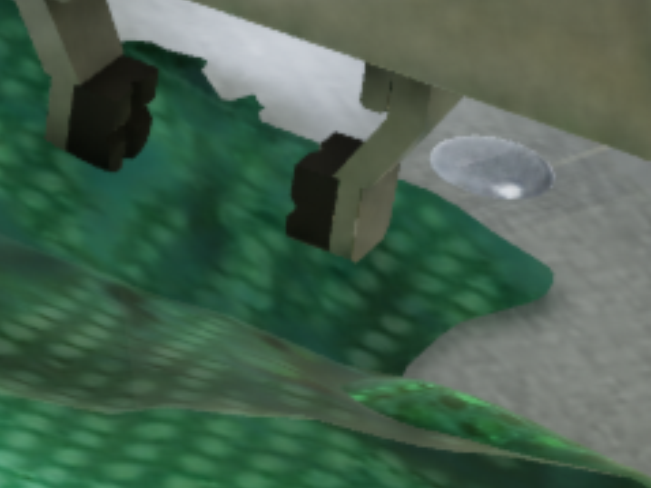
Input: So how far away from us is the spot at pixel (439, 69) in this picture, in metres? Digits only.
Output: 0.916
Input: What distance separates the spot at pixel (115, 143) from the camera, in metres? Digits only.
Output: 0.969
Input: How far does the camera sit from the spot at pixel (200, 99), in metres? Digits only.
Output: 1.008
